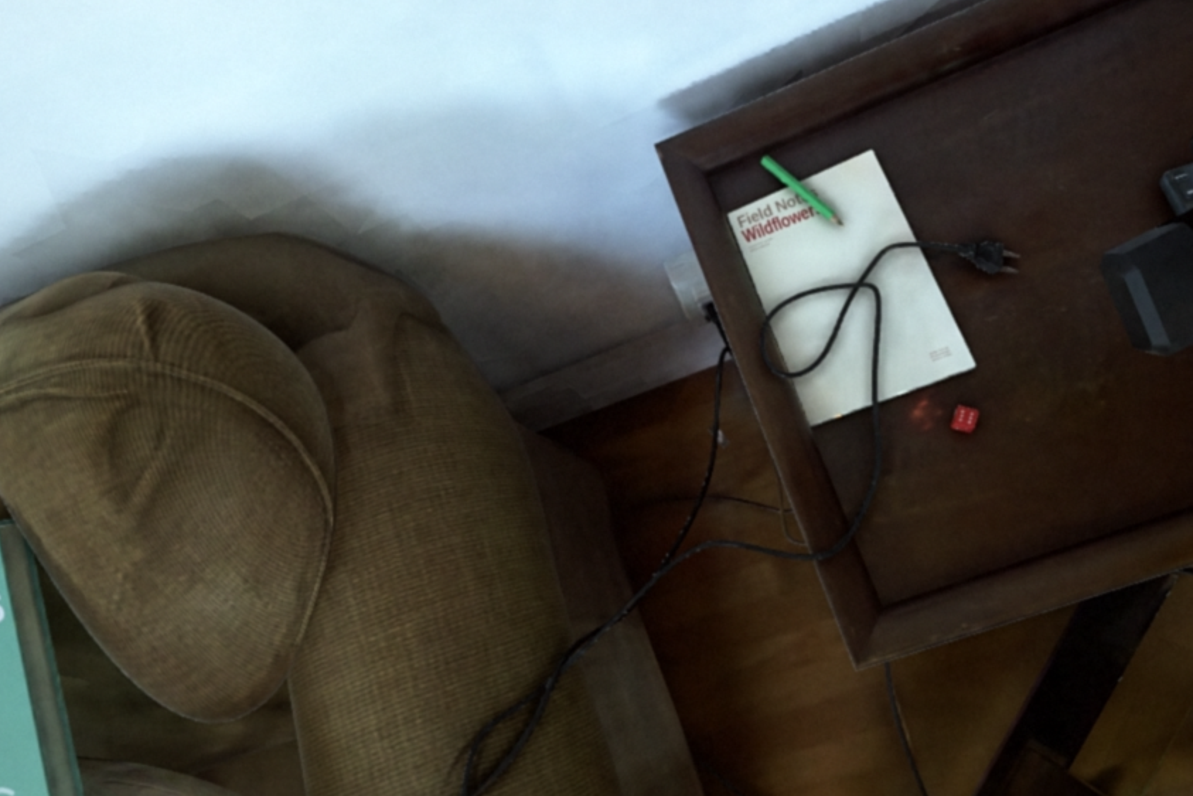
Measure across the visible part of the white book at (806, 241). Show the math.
Physical size ≈ 12.3 cm
Opposite edges: (747, 268), (897, 201)
Apparent size = √((897 - 747)² + (268 - 201)²) = 164 px
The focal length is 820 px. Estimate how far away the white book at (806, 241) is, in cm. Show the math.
Depth = focal length × physical size / apparent size = 820 × 12.3 / 164 = 61.5 cm
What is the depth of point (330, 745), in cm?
59.1
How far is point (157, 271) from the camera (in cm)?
65.9
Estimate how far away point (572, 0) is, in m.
0.57
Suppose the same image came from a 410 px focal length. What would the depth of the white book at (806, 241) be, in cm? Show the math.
Depth = focal length × physical size / apparent size = 410 × 12.3 / 164 = 30.8 cm
